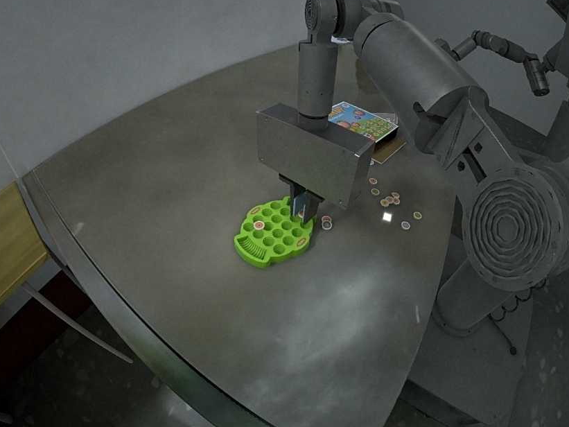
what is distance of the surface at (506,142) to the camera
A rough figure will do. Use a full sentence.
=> Seen from the camera, the surface at (506,142) lies at a depth of 11cm.
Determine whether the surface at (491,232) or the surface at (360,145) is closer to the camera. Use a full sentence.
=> When the surface at (491,232) and the surface at (360,145) are compared by distance to the camera, the closer is the surface at (491,232).
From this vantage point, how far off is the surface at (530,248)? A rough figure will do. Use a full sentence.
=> The camera depth at the surface at (530,248) is 9cm.
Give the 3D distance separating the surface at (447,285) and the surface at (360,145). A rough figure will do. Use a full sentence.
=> The Euclidean distance from the surface at (447,285) to the surface at (360,145) measures 57cm.
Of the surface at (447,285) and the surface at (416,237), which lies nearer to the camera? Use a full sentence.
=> The surface at (447,285) and the surface at (416,237) differ in depth, and the closer of them is the surface at (416,237).
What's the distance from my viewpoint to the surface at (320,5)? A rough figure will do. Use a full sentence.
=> The distance from the camera to the surface at (320,5) is 20cm.
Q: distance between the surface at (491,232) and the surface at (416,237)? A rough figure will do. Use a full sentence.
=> The direct distance between the surface at (491,232) and the surface at (416,237) works out to 36cm.
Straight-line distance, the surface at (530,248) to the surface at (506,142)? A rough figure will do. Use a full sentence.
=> A string stretched from the surface at (530,248) to the surface at (506,142) would measure 6cm.
